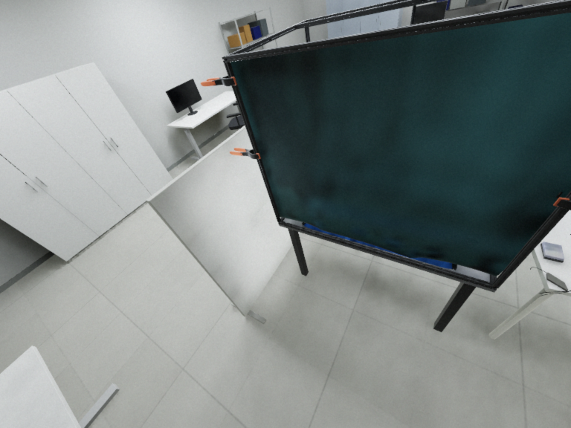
### Any idea how far the point at 510,53 is from the point at 368,116?
(A) 10 cm (B) 19 cm (C) 5 cm (D) 37 cm
D

### Any idea how far the point at 284,225 is from the point at 453,258?
(A) 97 cm (B) 152 cm (C) 238 cm
A

### Any idea how far the point at 401,114 is from the point at 366,154?
(A) 93 cm (B) 9 cm (C) 20 cm (D) 43 cm
C

### Where along the depth axis is the point at 453,258, counting from the camera?
(A) 107 cm (B) 56 cm
A

### Please determine whether the point at 366,154 is closer to the camera than the point at 401,114.
(A) Yes (B) No
B

